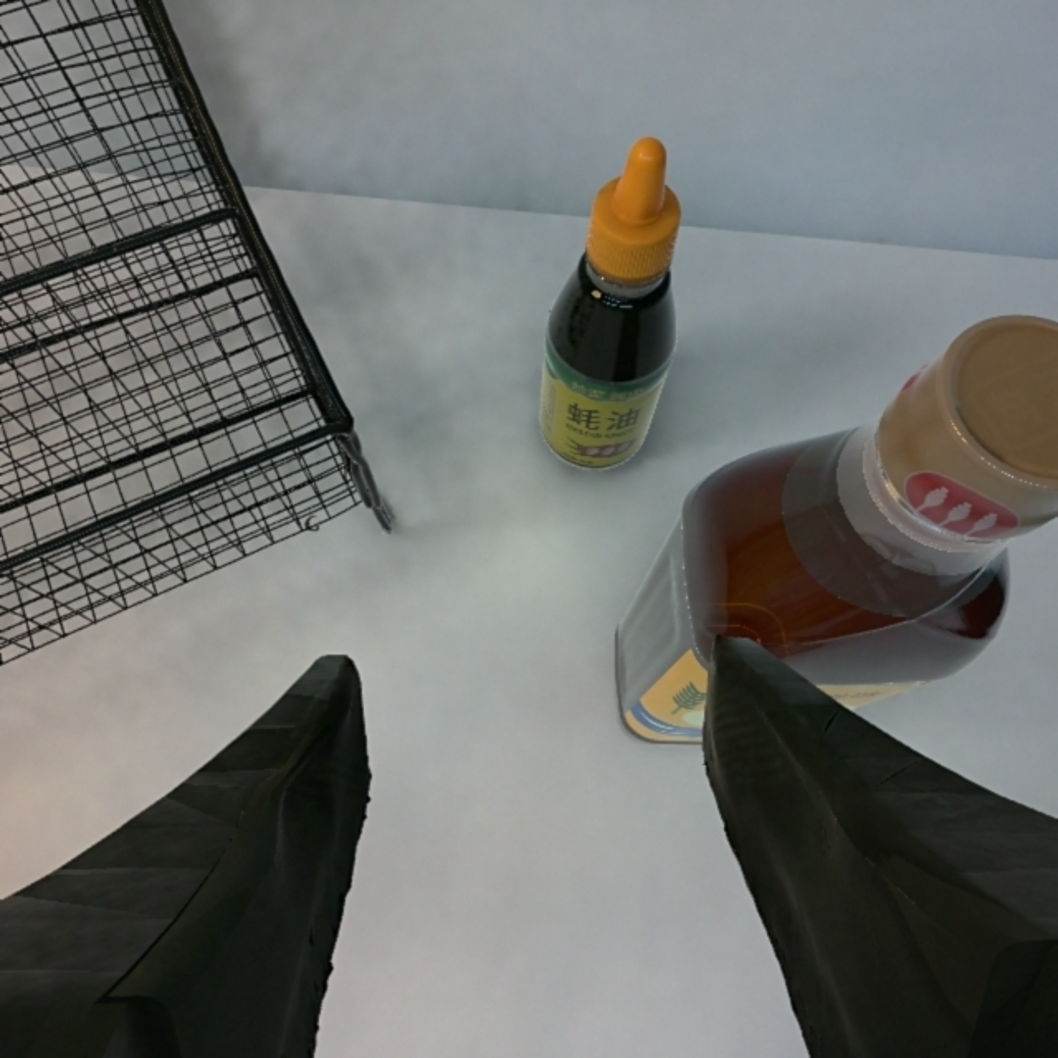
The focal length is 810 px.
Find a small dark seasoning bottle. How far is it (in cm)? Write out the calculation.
Location: (609, 405)
Endpoints: (543, 350), (665, 374)
Span in pixels = √((665 − 543)² + (374 − 350)²) = 124 px
Actual span ≈ 5.2 cm
Distance = focal length × actual span / span in pixels = 810 × 5.2 / 124 = 34.0 cm
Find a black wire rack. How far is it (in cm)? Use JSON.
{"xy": [217, 171], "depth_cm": 33.3}
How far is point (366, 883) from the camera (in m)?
0.338
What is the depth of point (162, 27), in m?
0.257
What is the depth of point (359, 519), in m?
0.395
